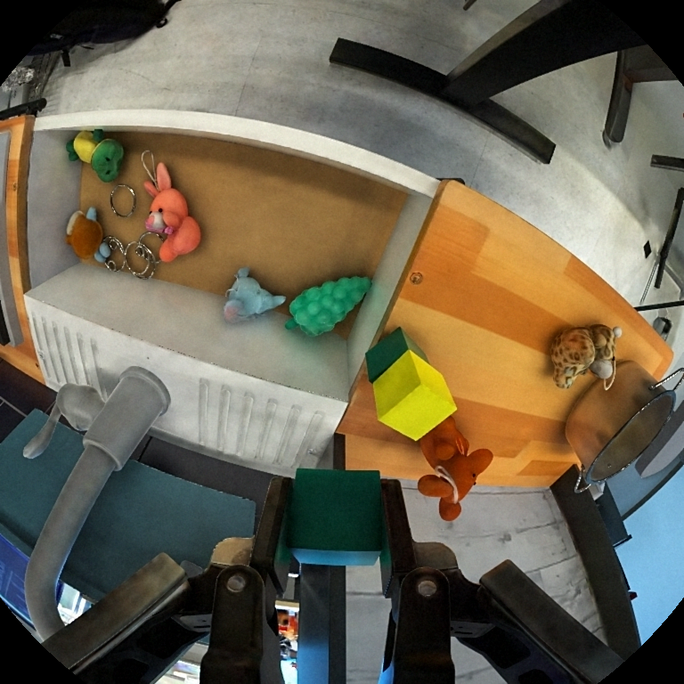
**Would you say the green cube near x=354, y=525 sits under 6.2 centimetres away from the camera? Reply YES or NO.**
NO.

